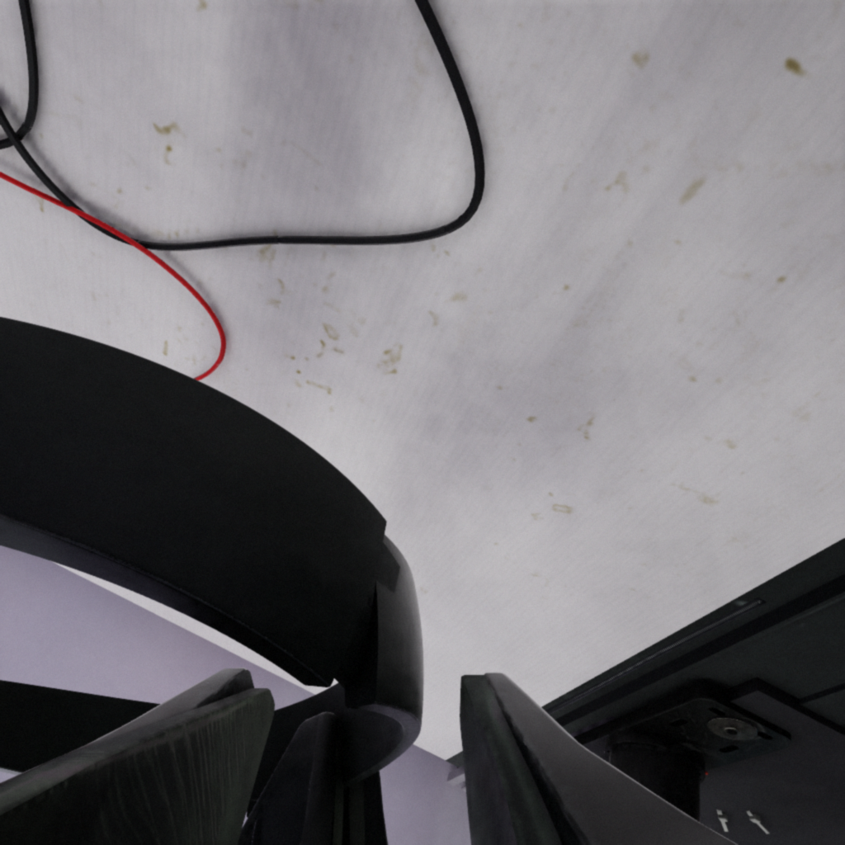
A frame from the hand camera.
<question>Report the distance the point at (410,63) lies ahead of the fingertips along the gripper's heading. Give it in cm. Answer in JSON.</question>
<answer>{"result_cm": 17.1}</answer>
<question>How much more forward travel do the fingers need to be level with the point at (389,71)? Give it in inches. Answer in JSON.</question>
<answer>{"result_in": 6.8}</answer>
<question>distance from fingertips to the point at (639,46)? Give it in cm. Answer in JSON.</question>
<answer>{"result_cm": 19.0}</answer>
